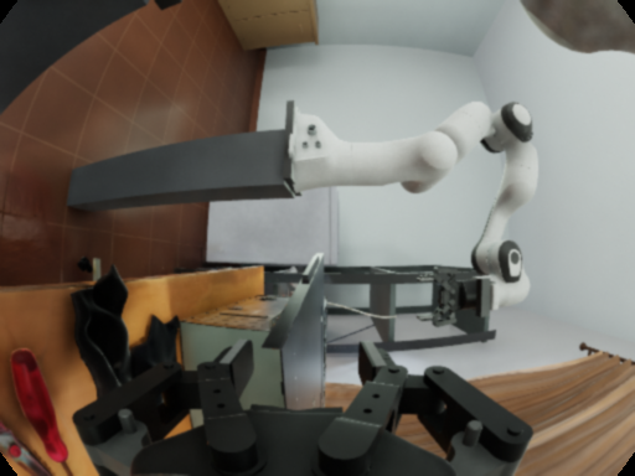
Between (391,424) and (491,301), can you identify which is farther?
(491,301)

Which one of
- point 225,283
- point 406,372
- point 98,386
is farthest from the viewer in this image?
point 225,283

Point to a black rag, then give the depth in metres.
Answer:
(106, 351), 0.162 metres

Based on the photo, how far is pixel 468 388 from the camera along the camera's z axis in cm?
7.4

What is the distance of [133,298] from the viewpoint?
0.23 meters

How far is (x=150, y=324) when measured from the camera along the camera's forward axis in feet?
0.81

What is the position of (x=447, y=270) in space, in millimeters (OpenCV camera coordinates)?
(315, 80, 586)

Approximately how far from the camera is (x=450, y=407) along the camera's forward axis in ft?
0.23

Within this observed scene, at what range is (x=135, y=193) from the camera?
61.5 centimetres

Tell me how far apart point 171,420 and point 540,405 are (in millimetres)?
1001

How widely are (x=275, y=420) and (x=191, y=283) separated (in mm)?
346

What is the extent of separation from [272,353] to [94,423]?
0.910ft

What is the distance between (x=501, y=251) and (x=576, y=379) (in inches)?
25.99

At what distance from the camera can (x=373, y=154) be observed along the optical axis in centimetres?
58.0

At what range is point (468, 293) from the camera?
554 millimetres

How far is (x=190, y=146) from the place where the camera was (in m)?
0.61

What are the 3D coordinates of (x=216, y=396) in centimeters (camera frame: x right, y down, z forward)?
(-3.2, 5.0, 6.9)

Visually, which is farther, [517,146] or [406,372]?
[517,146]
